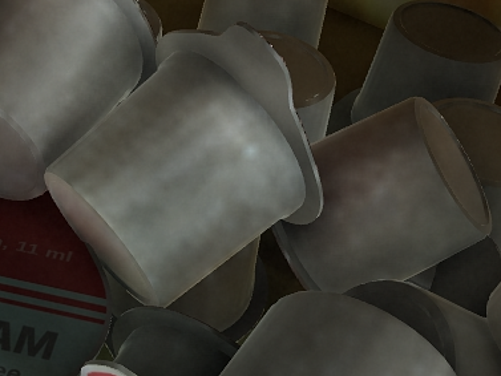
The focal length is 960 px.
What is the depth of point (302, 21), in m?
0.203
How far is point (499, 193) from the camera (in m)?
0.166
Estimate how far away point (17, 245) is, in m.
0.142
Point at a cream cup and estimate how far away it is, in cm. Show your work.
Position in the image: (186, 164)
Edges: (142, 84), (239, 250)
Span in pixels = √((239 − 142)² + (250 − 84)²) = 192 px
Real span ≈ 2.7 cm
Depth = focal length × real span / span in pixels = 960 × 2.7 / 192 = 13.5 cm
